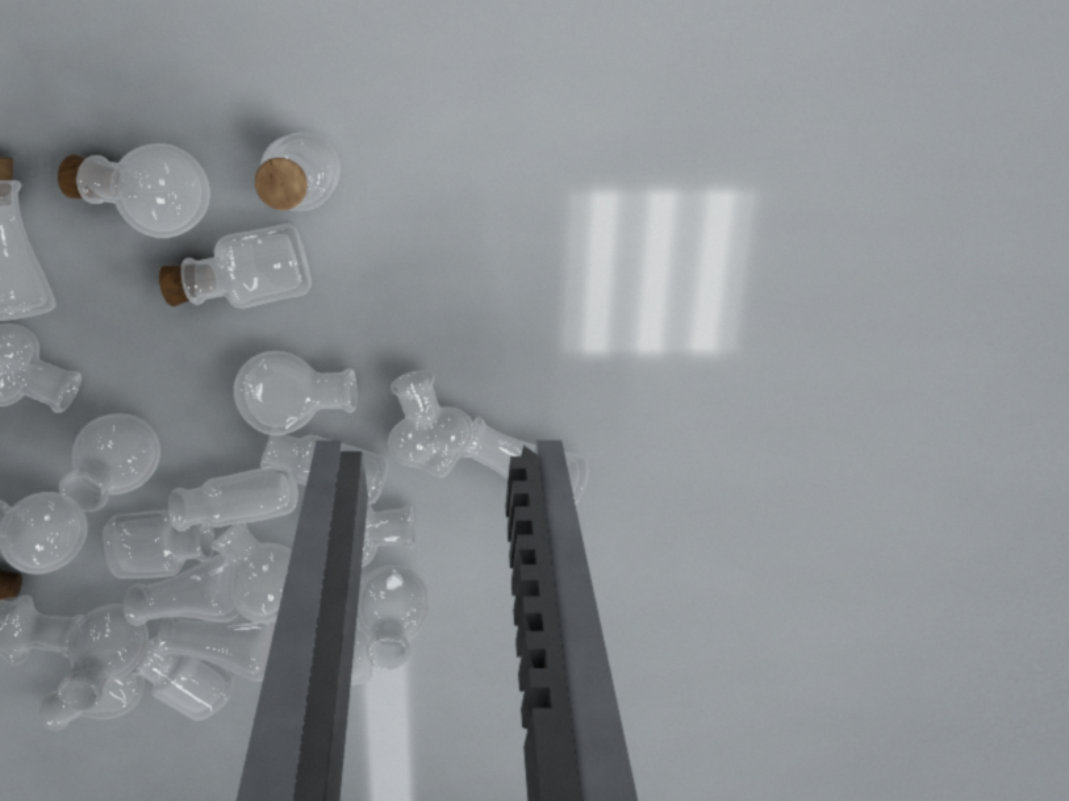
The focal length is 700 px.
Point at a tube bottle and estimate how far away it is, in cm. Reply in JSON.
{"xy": [251, 489], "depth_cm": 16.1}
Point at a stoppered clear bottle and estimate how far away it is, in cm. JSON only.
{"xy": [12, 261], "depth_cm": 14.3}
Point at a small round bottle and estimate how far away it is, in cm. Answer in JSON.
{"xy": [104, 451], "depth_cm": 15.1}
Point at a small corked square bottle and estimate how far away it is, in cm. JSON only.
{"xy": [242, 278], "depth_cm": 14.5}
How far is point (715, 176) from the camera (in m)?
0.15
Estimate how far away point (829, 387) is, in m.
0.16
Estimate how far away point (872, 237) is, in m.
0.15
